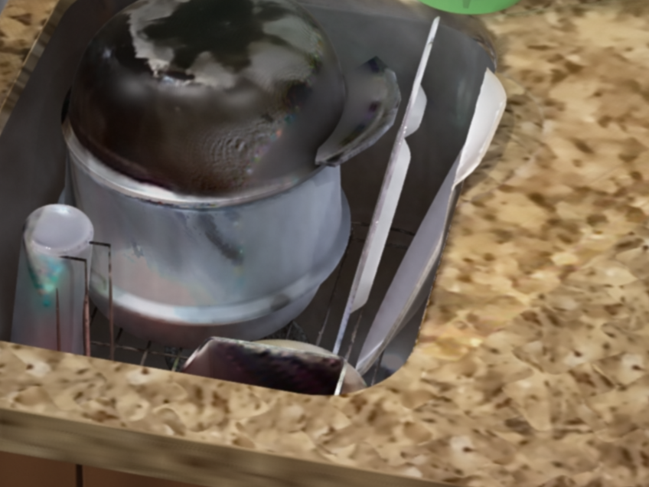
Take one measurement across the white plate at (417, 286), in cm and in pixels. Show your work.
Real size ≈ 21.7 cm
Edges: (380, 353), (501, 84)
Apparent size = √((501 − 380)² + (353 − 84)²) = 295 px
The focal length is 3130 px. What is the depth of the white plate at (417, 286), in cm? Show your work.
Depth = focal length × real size ÷ apparent size = 3130 × 21.7 ÷ 295 = 230.2 cm
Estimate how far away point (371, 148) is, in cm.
251.1
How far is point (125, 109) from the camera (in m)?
2.304
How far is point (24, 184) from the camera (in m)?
2.395
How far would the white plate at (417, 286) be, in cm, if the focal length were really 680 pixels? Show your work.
Depth = focal length × real size ÷ apparent size = 680 × 21.7 ÷ 295 = 50.0 cm
